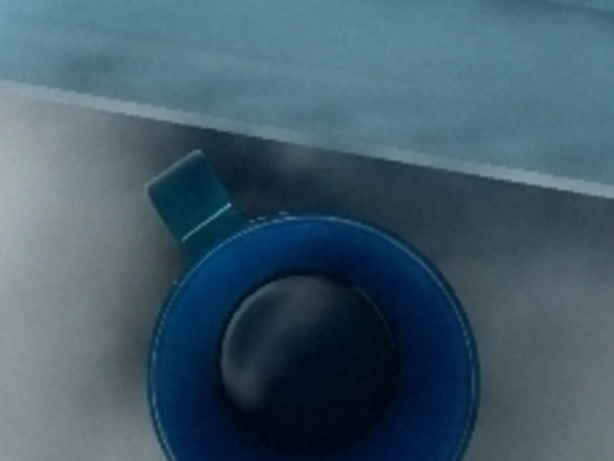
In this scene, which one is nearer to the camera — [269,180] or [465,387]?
[465,387]

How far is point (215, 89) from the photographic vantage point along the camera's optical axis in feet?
0.53

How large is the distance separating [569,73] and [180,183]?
0.08 m

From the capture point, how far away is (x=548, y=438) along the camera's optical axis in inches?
10.16

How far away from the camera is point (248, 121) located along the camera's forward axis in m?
0.17

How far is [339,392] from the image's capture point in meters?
0.25

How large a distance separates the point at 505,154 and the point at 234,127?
3.8cm

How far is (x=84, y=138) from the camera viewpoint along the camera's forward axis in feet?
0.85

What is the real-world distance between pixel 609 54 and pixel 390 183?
0.331 feet

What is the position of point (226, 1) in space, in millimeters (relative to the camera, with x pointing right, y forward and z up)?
(-11, 161, 31)

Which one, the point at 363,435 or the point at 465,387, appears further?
the point at 363,435

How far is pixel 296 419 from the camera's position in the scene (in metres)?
0.25

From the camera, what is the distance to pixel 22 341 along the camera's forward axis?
0.840 ft

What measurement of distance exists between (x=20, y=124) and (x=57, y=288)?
0.120ft

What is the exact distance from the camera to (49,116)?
25.8 centimetres

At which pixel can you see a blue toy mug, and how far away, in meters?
(253, 352), 0.254 meters

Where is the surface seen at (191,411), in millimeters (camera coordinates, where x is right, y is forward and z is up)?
(-23, 241, -36)
